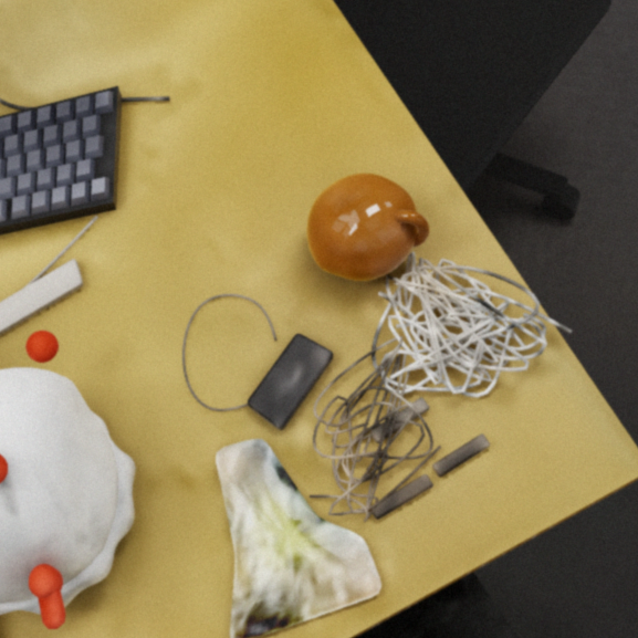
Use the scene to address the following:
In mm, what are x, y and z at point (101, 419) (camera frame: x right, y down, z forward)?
(-208, 96, 1074)

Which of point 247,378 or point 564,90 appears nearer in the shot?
point 247,378

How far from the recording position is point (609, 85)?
2.071 meters

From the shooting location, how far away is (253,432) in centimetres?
108.1

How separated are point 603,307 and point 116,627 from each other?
3.788ft

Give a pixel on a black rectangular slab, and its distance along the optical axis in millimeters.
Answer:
[281, 404], 1075 millimeters

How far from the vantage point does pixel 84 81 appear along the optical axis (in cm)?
122.9

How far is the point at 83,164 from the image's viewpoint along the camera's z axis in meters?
1.161

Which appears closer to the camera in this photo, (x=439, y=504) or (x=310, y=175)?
(x=439, y=504)

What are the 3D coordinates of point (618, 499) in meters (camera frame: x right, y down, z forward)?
(0.477, 0.287, 1.800)

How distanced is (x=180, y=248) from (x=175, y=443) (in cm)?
20.6

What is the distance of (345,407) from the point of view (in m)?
1.074

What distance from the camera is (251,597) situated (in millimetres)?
1018

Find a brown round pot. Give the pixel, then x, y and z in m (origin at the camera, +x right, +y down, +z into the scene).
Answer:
[365,222], at (0.044, -0.090, 1.061)

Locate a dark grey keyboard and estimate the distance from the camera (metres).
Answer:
[54, 174], 1.167 metres

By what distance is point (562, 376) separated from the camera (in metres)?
1.091

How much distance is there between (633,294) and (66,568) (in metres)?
1.253

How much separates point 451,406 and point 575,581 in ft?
2.604

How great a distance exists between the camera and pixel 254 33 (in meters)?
1.244

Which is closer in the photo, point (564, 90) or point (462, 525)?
point (462, 525)
